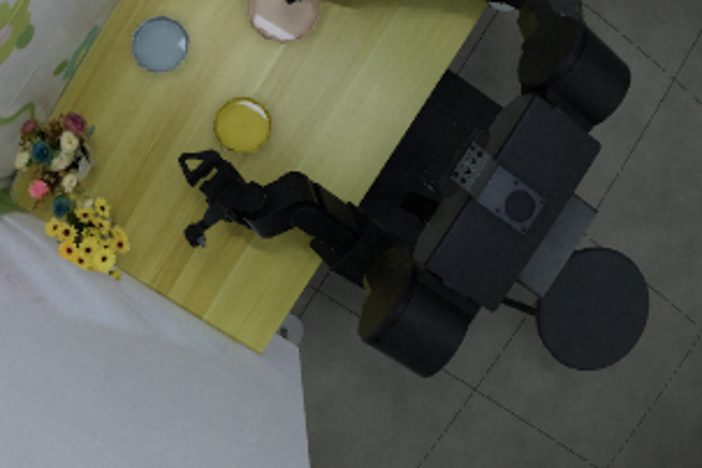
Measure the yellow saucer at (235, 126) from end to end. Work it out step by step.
Physical size ≈ 11.0 cm
Opposite edges: (222, 145), (263, 104)
Size in the image = sqrt((263 - 222)^2 + (145 - 104)^2) = 58 px
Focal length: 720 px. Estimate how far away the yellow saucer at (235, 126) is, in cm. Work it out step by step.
Distance from the camera = focal length * physical size / size in the image = 720 * 11.0 / 58 = 136.6 cm
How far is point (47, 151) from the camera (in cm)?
115.4
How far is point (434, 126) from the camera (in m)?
1.794
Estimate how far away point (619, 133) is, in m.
2.020
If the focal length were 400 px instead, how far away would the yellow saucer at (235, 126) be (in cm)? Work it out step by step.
Distance from the camera = focal length * physical size / size in the image = 400 * 11.0 / 58 = 75.9 cm
